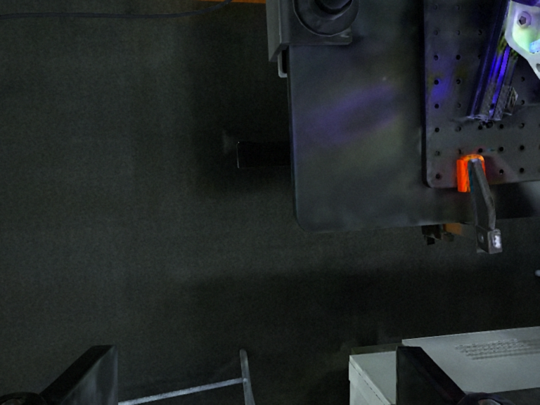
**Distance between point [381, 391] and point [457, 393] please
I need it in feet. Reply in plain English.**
Looks like 3.7ft.

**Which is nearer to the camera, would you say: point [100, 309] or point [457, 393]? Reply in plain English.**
Going with point [457, 393].

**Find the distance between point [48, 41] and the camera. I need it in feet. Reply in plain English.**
Maybe 3.9ft.

